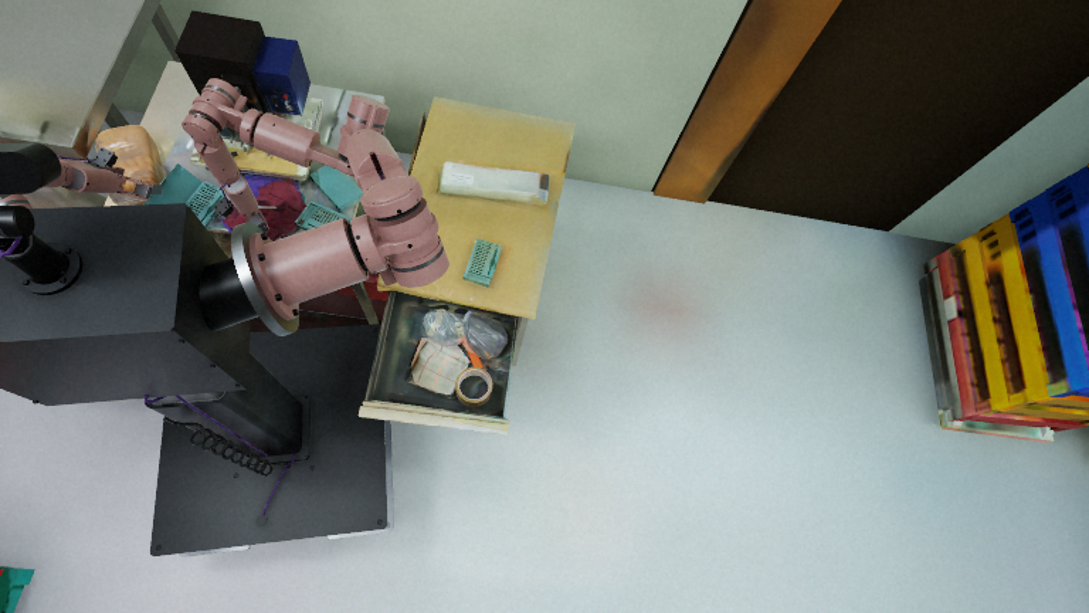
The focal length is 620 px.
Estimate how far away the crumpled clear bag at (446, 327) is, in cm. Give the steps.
True size ≈ 11.0 cm
Endpoints: (424, 320), (463, 333)
Size in the image = √((463 - 424)² + (333 - 320)²) = 41 px
Distance from the camera = focal length · true size / size in the image = 620 · 11.0 / 41 = 166.3 cm
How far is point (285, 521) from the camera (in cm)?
158.7
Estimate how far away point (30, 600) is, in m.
1.73
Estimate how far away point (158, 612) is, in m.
1.76
